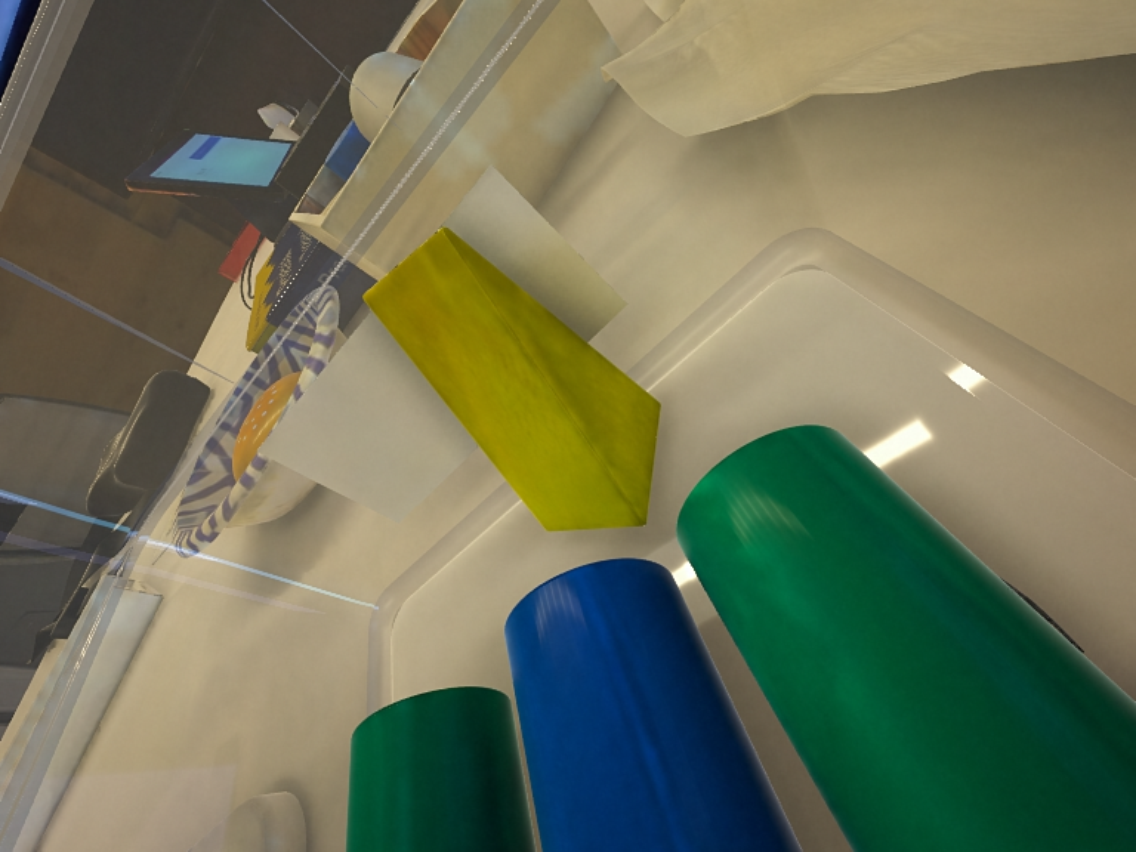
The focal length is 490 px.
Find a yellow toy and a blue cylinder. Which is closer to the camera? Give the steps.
Yellow toy: pixel (550, 432), depth ≈ 9.2 cm
Blue cylinder: pixel (592, 728), depth ≈ 5.7 cm
Depths: 5.7 < 9.2
Answer: blue cylinder
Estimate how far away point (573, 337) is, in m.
0.092
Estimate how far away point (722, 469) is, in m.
0.064
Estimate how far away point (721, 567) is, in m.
0.061
